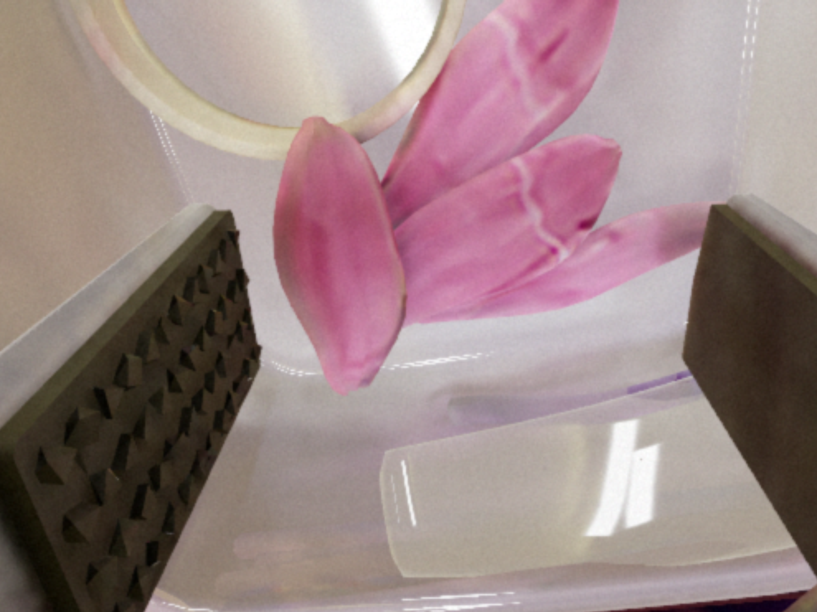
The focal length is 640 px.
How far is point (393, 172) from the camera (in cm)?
10.3
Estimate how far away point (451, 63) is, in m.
0.096
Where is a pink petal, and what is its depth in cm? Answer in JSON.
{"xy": [329, 208], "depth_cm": 9.3}
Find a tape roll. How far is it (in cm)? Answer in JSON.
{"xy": [118, 48], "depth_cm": 8.8}
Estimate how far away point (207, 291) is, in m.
0.074
